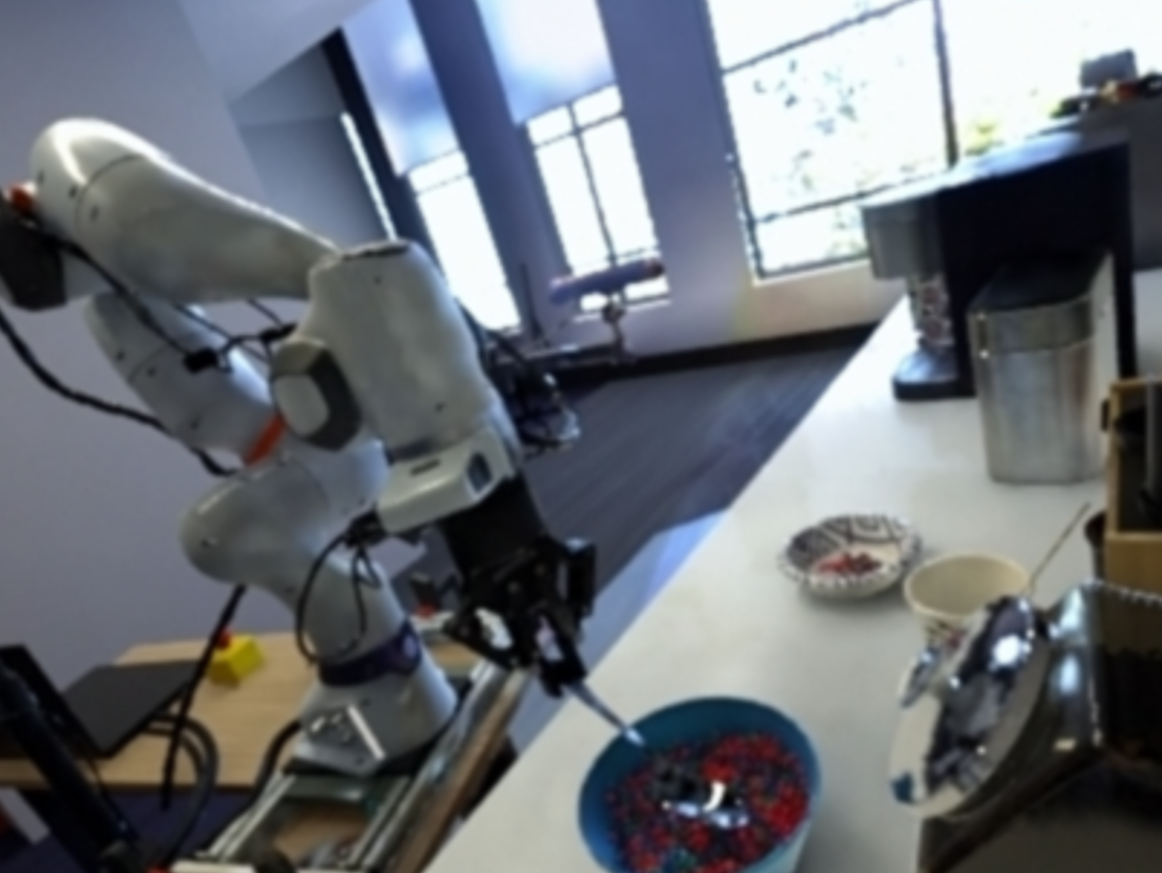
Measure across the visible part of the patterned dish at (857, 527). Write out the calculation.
True size: about 14.7 cm
Edges: (778, 555), (918, 555)
Apparent size = 918 - 778 = 140 px
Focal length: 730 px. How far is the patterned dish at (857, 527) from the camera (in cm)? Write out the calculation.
Distance from the camera = focal length * true size / apparent size = 730 * 14.7 / 140 = 76.7 cm
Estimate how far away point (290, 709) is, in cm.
116.0
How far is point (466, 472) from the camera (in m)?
0.450
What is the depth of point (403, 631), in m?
0.888
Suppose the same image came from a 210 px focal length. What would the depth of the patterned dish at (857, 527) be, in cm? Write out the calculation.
Distance from the camera = focal length * true size / apparent size = 210 * 14.7 / 140 = 22.1 cm
